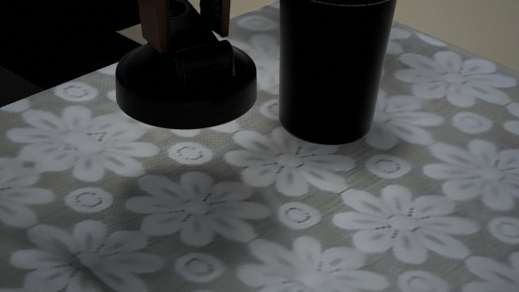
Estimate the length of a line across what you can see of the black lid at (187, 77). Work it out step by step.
True size ≈ 7.1 cm
Edge pixels: (146, 124), (223, 39)
Size in the image = √((223 - 146)² + (124 - 39)²) = 115 px
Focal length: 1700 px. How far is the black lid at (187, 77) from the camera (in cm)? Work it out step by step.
Distance from the camera = focal length · true size / size in the image = 1700 · 7.1 / 115 = 105.0 cm
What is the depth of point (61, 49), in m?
2.438
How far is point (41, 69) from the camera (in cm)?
247.2
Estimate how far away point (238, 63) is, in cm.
107.9
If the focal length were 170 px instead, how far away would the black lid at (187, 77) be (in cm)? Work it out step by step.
Distance from the camera = focal length · true size / size in the image = 170 · 7.1 / 115 = 10.5 cm
